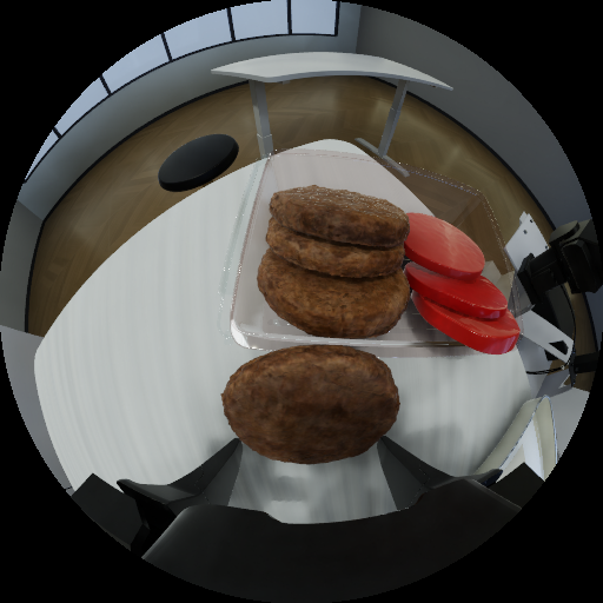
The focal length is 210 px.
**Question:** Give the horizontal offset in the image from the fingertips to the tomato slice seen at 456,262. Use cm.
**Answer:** 10.0 centimeters right

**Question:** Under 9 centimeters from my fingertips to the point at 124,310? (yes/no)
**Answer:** No

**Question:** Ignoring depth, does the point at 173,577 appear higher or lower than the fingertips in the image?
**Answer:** Lower

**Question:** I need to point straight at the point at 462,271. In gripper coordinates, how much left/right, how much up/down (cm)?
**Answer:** 10.0 centimeters right / 10.9 centimeters up

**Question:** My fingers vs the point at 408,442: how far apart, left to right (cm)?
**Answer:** 7.3 centimeters right

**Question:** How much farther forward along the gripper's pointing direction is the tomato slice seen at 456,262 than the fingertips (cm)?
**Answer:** 2.1 centimeters

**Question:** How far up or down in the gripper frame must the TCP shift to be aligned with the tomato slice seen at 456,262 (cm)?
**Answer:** 11.5 centimeters up

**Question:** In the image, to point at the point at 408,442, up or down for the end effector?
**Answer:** Down

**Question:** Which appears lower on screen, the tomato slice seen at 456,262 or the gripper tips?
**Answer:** The gripper tips

